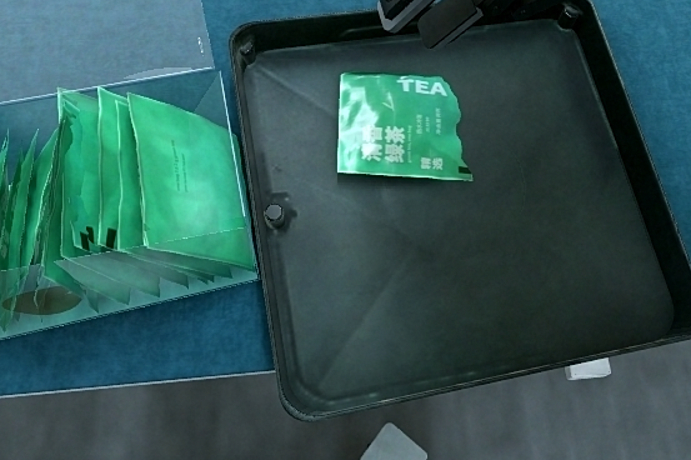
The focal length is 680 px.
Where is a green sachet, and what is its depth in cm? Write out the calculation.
Location: (394, 115)
Opposite edges: (338, 122), (456, 128)
Span in the image = √((456 - 338)² + (128 - 122)²) = 118 px
True span ≈ 8.7 cm
Distance = focal length × true span / span in the image = 680 × 8.7 / 118 = 50.1 cm
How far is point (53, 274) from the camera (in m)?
0.35
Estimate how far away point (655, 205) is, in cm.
46.5
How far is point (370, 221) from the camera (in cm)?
46.3
